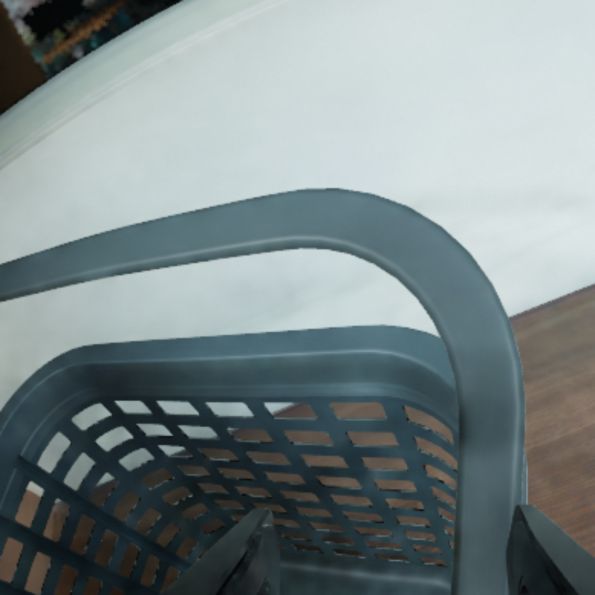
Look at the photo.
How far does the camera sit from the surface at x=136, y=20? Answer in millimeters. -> The camera is separated from the surface at x=136, y=20 by 347 millimeters.
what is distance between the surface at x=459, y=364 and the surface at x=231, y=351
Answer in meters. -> A straight line from the surface at x=459, y=364 to the surface at x=231, y=351 would be 0.137 meters long.
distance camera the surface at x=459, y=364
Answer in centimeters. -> The range from the camera to the surface at x=459, y=364 is 12.7 centimeters.
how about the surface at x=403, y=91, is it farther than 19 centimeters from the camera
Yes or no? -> Yes
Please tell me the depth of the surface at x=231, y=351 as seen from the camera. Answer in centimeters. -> Seen from the camera, the surface at x=231, y=351 lies at a depth of 24.5 centimeters.
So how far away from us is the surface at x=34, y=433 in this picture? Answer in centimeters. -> The estimated depth of the surface at x=34, y=433 from the camera is 30.7 centimeters.
